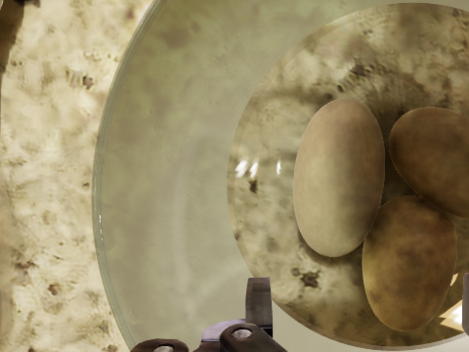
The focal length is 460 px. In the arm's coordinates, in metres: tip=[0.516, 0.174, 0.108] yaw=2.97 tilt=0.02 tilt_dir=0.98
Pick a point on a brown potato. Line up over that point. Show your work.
Brown potato: at (415, 267)
Where the gripper would land: (335, 232)
Error right in the image ≈ 0.042 m
Error up in the image ≈ -0.018 m
Image right, in the arm's axes = (cos(yaw), sin(yaw)) = (cos(2.97), sin(2.97)) = (-0.985, 0.171)
Image up, in the arm's axes = (-sin(yaw), cos(yaw)) = (-0.171, -0.985)
Move = error right × image right + error up × image up = 0.042 × (-0.985, 0.171) + (-0.018) × (-0.171, -0.985) = (-0.038, 0.025) m
Target = tip + move = (0.516, 0.174) + (-0.038, 0.025) = (0.478, 0.199) m
Length of the move = √((-0.038)² + 0.025²) = 0.045 m
Already lined up (within 0.02 m)? 0.045 ≥ 0.02, so no
